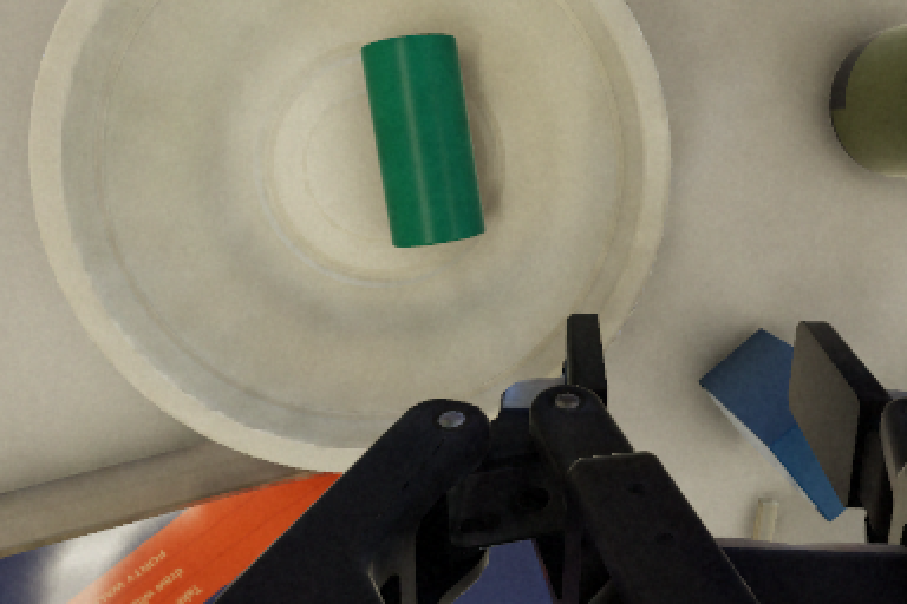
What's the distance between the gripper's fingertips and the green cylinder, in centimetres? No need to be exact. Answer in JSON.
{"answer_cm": 9}
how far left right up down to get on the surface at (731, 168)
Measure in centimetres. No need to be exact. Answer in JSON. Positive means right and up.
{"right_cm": 3, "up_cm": 2}
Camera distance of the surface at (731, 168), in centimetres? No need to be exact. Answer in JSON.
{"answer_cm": 26}
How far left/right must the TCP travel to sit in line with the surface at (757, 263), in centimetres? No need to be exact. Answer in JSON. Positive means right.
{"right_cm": 4}
